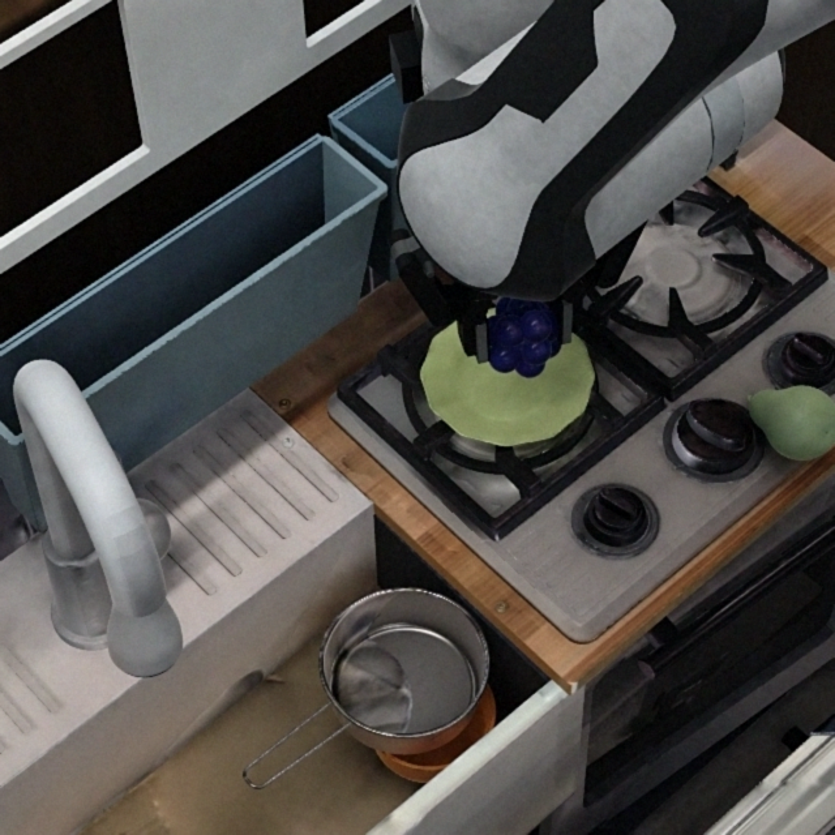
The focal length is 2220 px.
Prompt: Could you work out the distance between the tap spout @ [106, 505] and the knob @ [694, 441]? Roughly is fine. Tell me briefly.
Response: Estimated: 0.4 meters.

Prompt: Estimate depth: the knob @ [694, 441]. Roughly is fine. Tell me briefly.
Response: Somewhere near 1.3 meters.

